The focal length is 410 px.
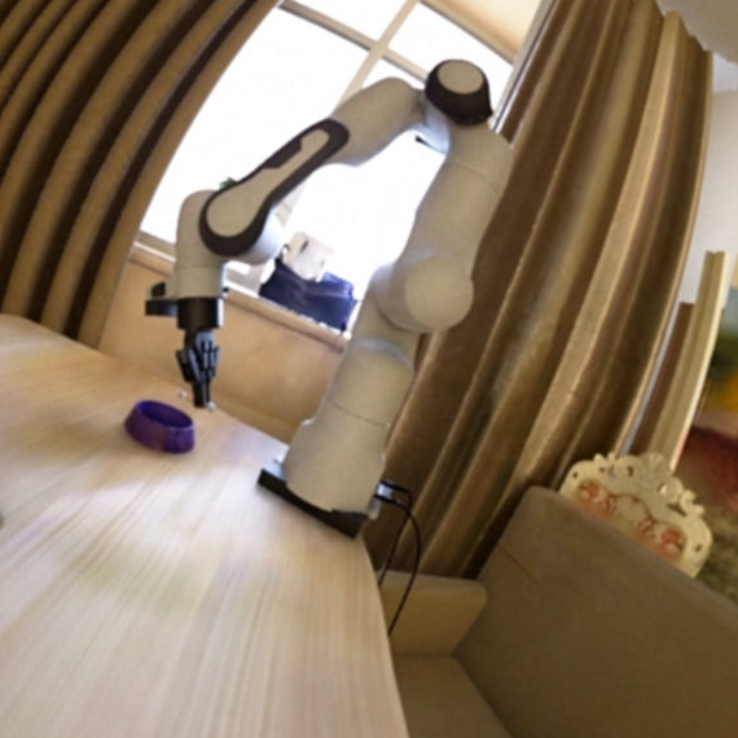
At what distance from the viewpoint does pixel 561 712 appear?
1.660ft

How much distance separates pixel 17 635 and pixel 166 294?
0.52 meters

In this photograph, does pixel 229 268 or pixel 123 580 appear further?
pixel 229 268

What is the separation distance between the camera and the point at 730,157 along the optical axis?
40.02 inches

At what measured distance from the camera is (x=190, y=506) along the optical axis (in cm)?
44.6

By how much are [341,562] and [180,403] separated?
0.47 meters

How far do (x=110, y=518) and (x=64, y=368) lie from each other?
16.65 inches

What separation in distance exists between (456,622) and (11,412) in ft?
3.00

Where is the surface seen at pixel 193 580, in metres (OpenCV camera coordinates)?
(-0.165, 0.196, 0.327)

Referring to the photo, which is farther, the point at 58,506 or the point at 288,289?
the point at 288,289

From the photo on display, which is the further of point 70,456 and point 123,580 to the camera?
point 70,456

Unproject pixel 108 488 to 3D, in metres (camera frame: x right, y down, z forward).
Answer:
(-0.295, 0.134, 0.387)

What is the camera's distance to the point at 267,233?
537 mm

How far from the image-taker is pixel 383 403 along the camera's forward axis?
1.856ft

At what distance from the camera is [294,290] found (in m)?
1.01

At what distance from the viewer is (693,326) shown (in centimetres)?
91.6

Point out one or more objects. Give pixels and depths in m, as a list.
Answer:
- whitish box (317, 253): 1.030 m
- dark blue container (299, 294): 1.019 m
- purple bowl (165, 431): 0.537 m

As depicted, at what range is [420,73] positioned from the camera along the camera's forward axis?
130.1 cm
